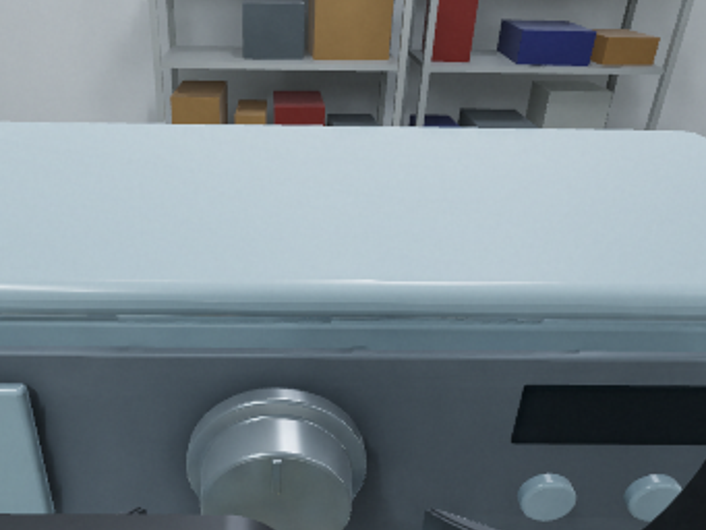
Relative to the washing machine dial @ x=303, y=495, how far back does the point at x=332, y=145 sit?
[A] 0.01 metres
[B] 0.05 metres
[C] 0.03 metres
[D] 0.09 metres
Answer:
D
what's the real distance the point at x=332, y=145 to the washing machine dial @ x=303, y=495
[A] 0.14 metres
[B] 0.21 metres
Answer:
A
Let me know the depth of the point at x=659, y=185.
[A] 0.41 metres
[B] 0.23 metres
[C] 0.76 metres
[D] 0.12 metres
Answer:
B
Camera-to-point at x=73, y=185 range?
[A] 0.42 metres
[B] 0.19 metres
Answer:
B
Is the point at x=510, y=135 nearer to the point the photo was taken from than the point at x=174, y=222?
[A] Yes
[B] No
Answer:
B
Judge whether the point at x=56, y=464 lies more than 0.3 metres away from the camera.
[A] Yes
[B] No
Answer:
B
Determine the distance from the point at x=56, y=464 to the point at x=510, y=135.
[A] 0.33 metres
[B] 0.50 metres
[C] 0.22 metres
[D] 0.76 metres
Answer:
C
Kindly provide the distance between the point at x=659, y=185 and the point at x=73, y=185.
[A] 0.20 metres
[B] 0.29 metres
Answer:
A
